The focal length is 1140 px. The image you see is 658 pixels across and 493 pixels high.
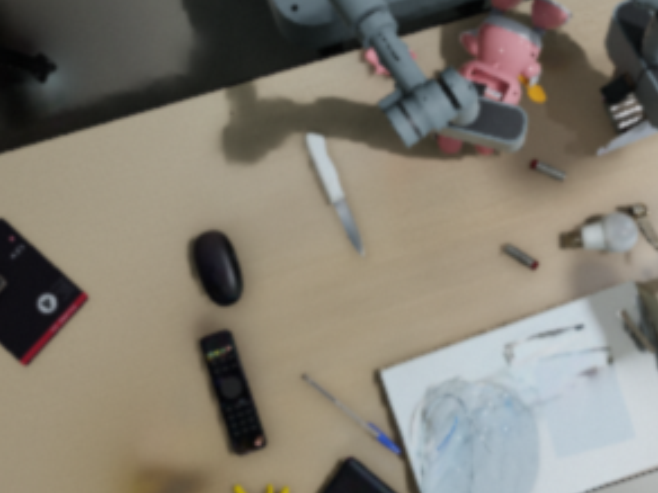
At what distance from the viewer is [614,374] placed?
4.977 ft

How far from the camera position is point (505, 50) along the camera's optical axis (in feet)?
4.90

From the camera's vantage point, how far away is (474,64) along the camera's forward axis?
1.52m

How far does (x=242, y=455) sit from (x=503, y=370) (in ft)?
1.19

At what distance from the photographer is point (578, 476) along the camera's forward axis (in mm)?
1500

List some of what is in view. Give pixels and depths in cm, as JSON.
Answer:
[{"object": "black remote control", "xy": [230, 374], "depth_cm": 152.1}, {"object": "white light bulb", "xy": [618, 228], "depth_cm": 150.8}]

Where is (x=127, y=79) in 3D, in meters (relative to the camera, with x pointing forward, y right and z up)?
(2.376, -0.424, 0.351)

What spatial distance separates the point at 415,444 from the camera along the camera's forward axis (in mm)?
1506

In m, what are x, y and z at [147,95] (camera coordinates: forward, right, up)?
(2.372, -0.381, 0.317)

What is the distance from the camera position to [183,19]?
2.39 meters

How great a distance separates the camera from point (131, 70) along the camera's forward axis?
93.66 inches

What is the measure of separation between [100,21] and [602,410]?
1.41 m

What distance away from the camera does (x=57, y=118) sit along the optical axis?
2365 mm

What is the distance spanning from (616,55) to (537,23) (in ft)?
0.37
